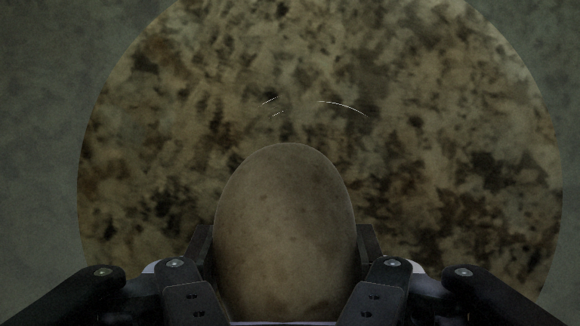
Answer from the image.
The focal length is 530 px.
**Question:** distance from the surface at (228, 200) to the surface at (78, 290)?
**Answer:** roughly 57 millimeters

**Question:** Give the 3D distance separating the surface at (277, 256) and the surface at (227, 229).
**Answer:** It comes to 20 millimeters.

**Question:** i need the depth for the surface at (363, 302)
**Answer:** The camera is 125 millimeters from the surface at (363, 302).

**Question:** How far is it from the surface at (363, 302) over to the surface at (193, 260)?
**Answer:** Approximately 62 millimeters.

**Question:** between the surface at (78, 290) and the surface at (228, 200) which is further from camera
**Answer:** The surface at (228, 200), by depth.

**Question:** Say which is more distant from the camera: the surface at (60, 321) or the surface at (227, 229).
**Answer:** I'd go with the surface at (227, 229).

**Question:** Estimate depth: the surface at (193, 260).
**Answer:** It's about 165 millimeters away.

